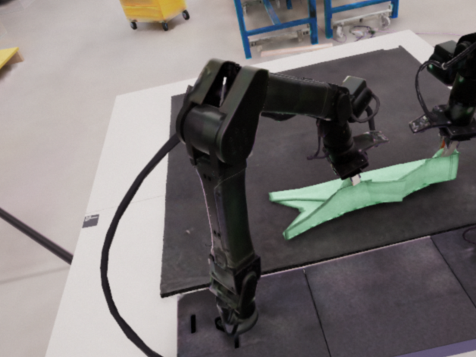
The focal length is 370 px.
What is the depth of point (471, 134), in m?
0.738
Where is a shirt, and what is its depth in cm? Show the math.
Position in the image: (341, 197)
Edge pixels: (299, 211), (457, 170)
Size in pixels = √((457 − 299)² + (211 − 170)²) = 163 px
True size ≈ 38.4 cm
Distance = focal length × true size ÷ size in pixels = 370 × 38.4 ÷ 163 = 87.2 cm
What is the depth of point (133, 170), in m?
1.226
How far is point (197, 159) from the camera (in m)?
0.508
